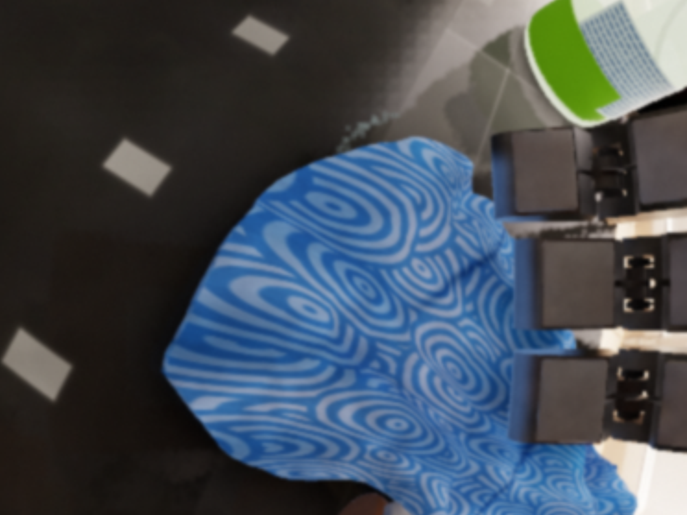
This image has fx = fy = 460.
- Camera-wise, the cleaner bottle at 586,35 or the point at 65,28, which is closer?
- The point at 65,28
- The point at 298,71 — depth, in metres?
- 0.151 metres
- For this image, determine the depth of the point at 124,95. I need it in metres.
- 0.119 metres
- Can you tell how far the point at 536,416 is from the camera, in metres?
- 0.126 metres
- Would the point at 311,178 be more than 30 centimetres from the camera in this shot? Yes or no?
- No
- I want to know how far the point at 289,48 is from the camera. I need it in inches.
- 5.9 inches
